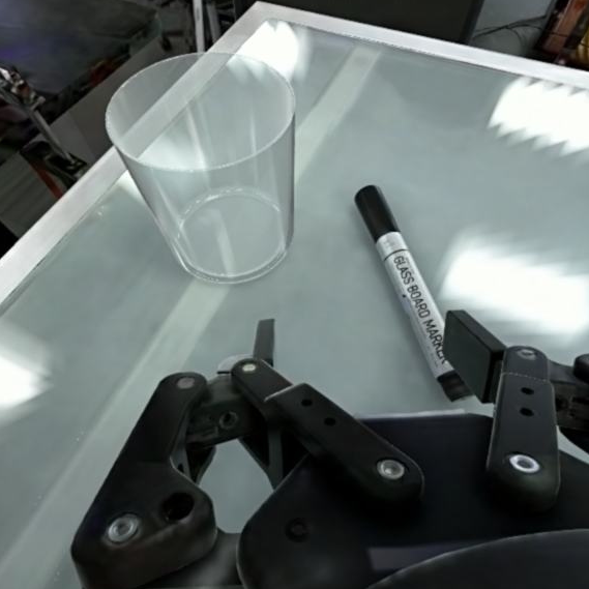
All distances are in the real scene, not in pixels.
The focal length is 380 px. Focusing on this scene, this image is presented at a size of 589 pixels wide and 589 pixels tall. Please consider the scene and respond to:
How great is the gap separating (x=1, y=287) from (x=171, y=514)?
0.221m

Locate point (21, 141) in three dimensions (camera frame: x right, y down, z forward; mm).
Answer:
(-234, -131, 329)

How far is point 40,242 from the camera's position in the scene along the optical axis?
24.2 centimetres

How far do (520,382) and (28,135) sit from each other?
0.405 metres

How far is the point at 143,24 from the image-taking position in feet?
1.308

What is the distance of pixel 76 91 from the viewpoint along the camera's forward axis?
14.04 inches

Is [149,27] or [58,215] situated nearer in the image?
[58,215]

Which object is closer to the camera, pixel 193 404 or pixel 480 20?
pixel 193 404

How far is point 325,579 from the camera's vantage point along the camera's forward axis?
0.195ft

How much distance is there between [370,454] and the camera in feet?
0.248

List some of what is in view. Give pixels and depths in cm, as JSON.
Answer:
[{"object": "clear cup", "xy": [235, 206], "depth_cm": 16.6}, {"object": "marker", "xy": [408, 277], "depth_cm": 20.6}]

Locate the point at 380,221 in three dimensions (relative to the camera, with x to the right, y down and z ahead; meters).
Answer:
(0.051, -0.043, 0.226)

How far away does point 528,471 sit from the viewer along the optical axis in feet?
0.230

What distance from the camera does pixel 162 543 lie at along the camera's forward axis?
0.065 meters

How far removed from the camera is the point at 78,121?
5.287ft

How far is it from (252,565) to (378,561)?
0.83 inches

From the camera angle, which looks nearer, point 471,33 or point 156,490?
point 156,490

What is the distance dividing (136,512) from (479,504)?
0.064 metres
